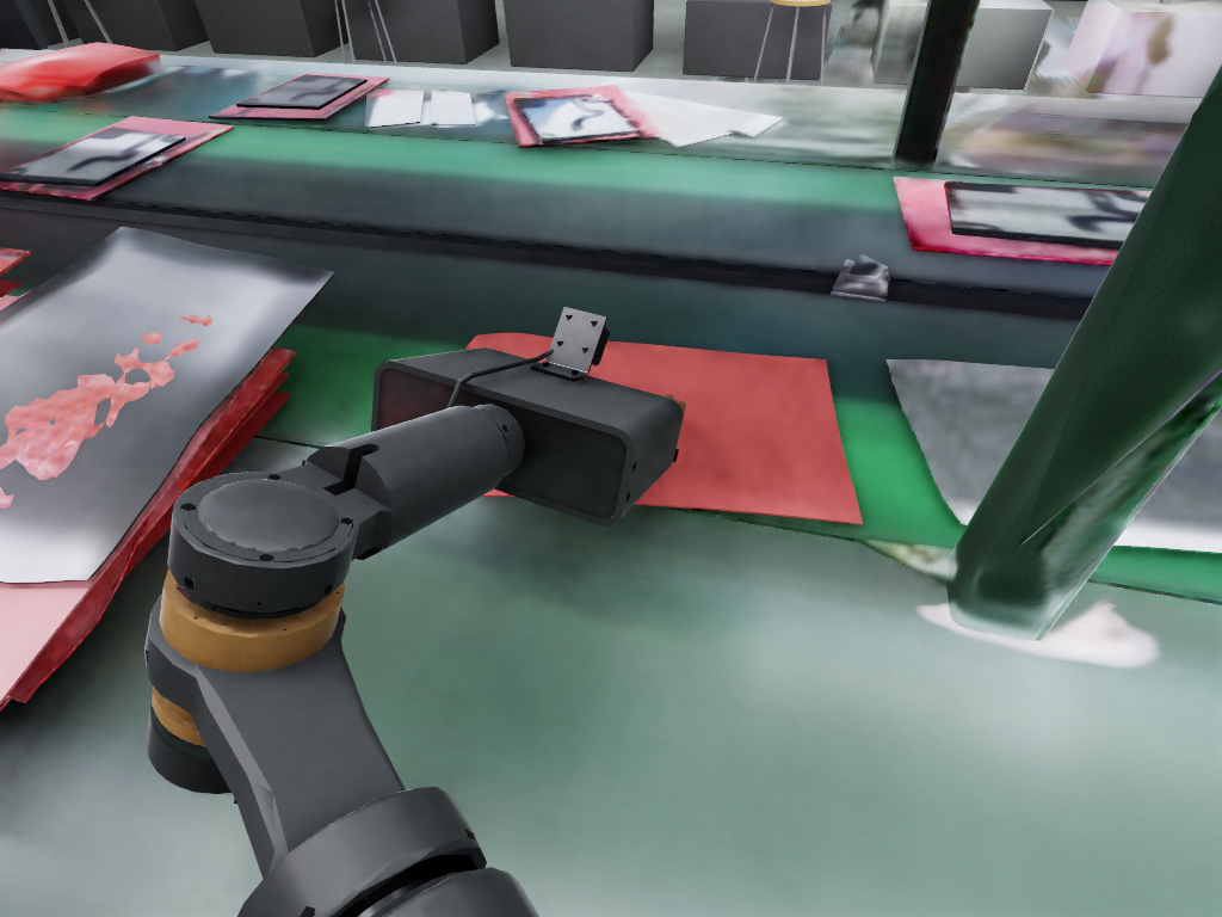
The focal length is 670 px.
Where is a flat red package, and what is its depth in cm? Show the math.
Location: (603, 93)
Edges: (510, 121), (639, 111)
Size in the image = sqrt((639 - 510)^2 + (121 - 111)^2) = 129 px
Physical size: about 19.8 cm
Depth = focal length * physical size / size in the image = 670 * 19.8 / 129 = 102.8 cm
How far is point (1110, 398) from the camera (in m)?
0.245
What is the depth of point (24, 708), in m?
0.331
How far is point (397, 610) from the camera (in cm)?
36.9
